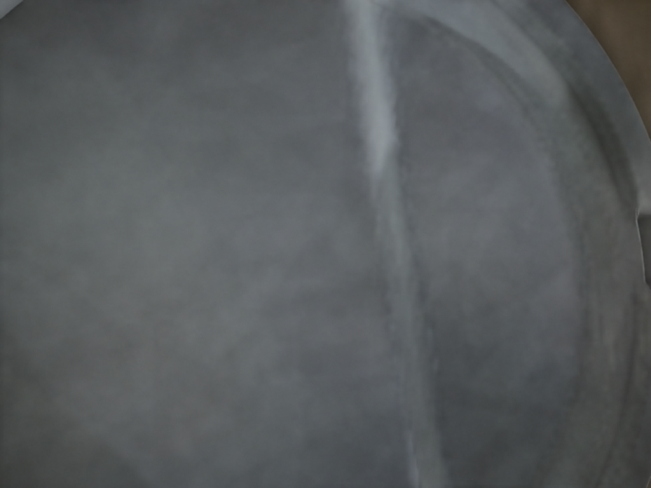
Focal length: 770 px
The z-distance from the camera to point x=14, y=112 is 0.06 m.
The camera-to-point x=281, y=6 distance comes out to 0.06 m.
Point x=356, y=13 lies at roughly 0.07 m from the camera.
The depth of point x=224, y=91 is 0.06 m.
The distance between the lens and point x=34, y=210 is 0.06 m.
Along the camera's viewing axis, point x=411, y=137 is 0.07 m out.
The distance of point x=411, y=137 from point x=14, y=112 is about 0.03 m.
